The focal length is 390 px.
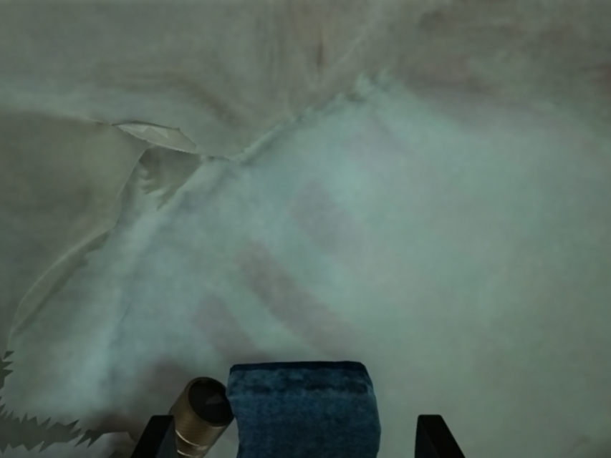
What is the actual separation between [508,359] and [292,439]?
10.7cm

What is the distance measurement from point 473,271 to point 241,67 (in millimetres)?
131

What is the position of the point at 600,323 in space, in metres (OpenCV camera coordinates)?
(0.132, 0.043, 0.181)

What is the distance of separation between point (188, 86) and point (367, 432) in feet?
0.527

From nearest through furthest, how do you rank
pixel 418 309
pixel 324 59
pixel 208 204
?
pixel 324 59 < pixel 208 204 < pixel 418 309

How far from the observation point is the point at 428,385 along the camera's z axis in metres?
0.192

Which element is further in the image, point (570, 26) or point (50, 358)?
point (50, 358)

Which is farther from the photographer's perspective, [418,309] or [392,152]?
[418,309]

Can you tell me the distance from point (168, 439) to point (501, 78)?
15.7cm

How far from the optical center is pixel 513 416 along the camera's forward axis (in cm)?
20.1

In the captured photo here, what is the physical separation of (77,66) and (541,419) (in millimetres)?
243

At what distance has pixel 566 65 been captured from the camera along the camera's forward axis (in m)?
0.127

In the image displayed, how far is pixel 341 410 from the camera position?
0.169 m

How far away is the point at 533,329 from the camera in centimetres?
18.2

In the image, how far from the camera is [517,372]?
190 mm

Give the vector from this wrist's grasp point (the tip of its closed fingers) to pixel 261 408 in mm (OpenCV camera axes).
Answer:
(-16, 12, 33)

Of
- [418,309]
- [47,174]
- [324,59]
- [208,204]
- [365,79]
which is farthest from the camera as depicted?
[418,309]

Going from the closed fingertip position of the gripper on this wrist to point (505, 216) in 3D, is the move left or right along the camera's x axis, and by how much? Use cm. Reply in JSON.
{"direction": "right", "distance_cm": 8.4}

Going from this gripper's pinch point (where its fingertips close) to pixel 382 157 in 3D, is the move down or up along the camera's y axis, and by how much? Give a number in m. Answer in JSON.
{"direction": "up", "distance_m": 0.094}

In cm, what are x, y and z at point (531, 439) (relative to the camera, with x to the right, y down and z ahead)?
(11.7, 10.9, 20.7)

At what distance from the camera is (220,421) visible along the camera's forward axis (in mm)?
172

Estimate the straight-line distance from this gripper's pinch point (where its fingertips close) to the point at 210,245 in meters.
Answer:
0.075

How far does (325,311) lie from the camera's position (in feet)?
0.574

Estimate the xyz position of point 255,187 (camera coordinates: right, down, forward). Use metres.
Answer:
(-0.020, -0.016, 0.153)

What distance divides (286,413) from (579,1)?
0.170 meters

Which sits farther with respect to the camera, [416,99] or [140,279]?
[140,279]

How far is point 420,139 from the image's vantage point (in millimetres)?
147
